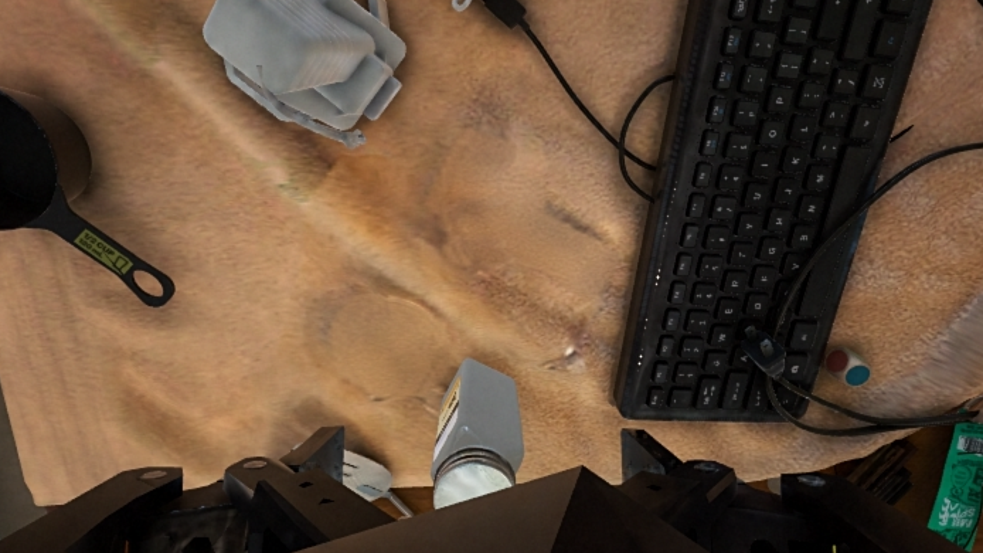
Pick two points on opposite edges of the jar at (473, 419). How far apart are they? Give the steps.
Actual size ≈ 5.4 cm
Opposite edges: (439, 419), (520, 419)
Apparent size = 520 − 439 = 81 px
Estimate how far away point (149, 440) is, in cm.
36.4
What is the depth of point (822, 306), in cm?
32.5
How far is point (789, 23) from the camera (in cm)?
27.3
